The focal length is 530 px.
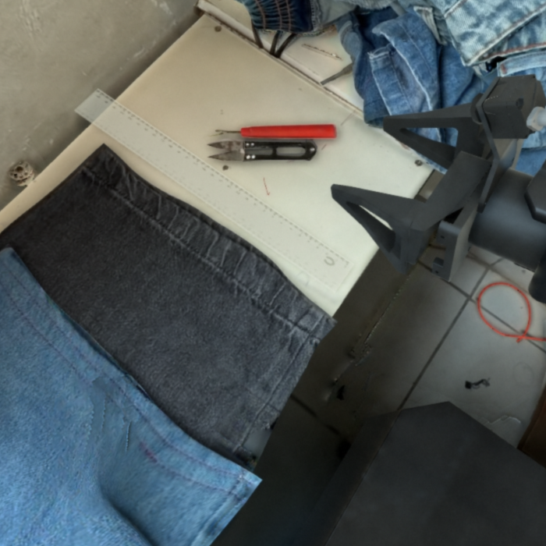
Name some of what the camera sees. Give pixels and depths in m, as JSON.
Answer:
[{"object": "red seam ripper", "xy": [331, 129], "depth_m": 0.515}, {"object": "black denim trousers", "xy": [206, 358], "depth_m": 0.436}, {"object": "small black thread snips", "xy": [257, 145], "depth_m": 0.505}, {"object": "clear plastic ruler", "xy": [313, 265], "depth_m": 0.475}]

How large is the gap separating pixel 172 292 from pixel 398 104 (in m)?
0.27

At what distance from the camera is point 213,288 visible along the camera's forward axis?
1.494 feet

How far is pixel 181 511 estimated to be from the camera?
1.273ft

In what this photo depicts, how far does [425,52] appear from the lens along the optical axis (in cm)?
45.9

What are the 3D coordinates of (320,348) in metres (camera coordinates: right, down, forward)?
(0.107, 0.169, 1.209)

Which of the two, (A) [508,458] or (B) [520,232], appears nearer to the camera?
(B) [520,232]

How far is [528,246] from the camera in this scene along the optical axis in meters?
0.33

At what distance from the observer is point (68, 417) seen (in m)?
0.40

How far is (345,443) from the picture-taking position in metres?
1.15

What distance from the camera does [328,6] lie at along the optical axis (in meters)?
0.49

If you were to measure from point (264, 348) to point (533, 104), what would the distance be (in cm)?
26.7

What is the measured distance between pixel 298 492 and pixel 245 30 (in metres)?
0.90

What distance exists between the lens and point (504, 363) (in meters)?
1.25

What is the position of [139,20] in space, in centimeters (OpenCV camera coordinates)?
(-13.0, -24.5, 49.8)

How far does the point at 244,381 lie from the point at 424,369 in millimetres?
880

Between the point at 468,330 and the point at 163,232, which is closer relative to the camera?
the point at 163,232

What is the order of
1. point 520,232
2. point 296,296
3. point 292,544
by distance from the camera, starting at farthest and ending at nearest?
point 292,544
point 296,296
point 520,232
